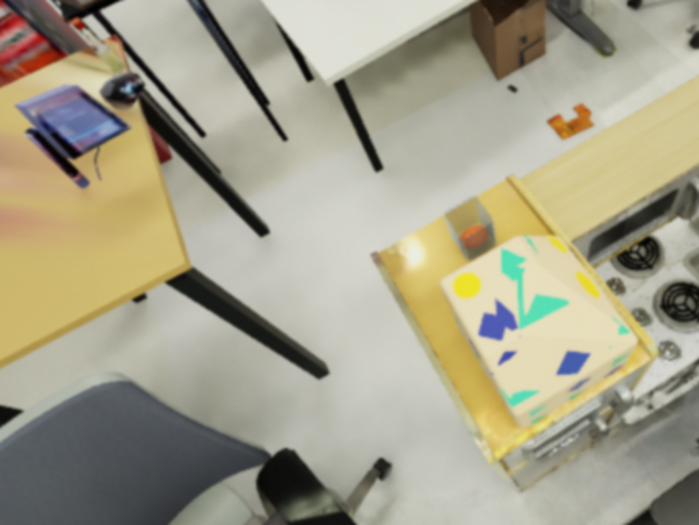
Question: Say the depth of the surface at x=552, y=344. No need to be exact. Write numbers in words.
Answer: Two feet.

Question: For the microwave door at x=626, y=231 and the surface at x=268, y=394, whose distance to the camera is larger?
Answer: The surface at x=268, y=394.

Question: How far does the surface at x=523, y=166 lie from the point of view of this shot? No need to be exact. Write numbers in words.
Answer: Seven feet.

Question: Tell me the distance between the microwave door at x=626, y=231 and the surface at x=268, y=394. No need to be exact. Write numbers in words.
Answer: Five feet.

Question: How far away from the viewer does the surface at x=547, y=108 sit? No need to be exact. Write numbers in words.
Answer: Seven feet.

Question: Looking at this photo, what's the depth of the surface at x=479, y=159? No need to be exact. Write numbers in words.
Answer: Seven feet.

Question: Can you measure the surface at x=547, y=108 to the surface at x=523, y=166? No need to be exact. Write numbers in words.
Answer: One foot.

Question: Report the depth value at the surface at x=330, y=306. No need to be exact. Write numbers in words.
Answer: Seven feet.

